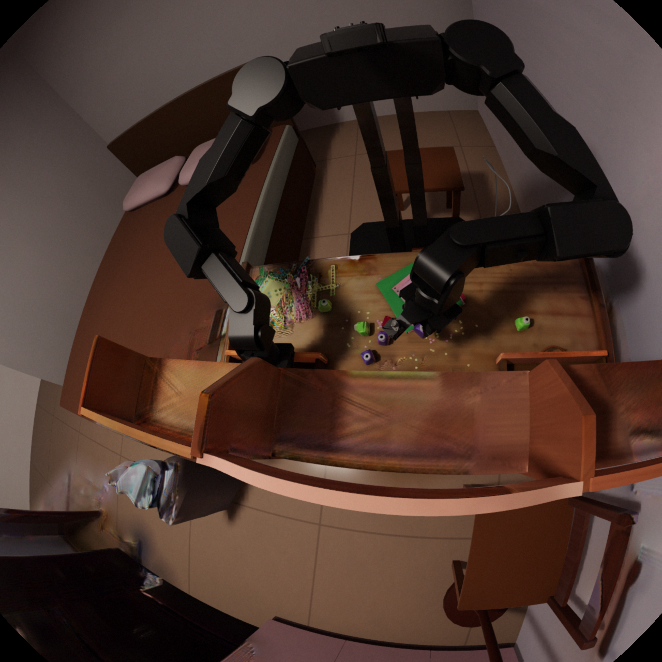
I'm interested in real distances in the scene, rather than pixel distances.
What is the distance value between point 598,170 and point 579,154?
41 mm

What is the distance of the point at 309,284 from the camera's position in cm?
78.8

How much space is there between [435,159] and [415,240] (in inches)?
23.24

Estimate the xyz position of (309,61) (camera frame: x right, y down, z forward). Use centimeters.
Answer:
(-3.6, -44.8, 35.5)

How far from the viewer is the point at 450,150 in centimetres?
121.5

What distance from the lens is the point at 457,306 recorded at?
1.605 feet

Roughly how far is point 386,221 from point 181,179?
4.901 ft

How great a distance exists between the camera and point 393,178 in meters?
1.24

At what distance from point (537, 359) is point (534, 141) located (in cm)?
41.3

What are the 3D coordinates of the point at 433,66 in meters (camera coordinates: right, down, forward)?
(0.168, -0.433, 0.335)

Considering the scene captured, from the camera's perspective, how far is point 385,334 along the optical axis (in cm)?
65.3

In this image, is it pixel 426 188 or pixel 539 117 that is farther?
pixel 426 188

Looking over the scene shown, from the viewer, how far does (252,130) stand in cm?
46.7

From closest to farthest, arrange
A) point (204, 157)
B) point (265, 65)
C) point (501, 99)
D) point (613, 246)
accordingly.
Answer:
1. point (613, 246)
2. point (501, 99)
3. point (265, 65)
4. point (204, 157)

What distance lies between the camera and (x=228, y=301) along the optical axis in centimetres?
52.5

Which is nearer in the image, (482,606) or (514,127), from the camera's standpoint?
(514,127)

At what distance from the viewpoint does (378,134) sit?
61.7cm

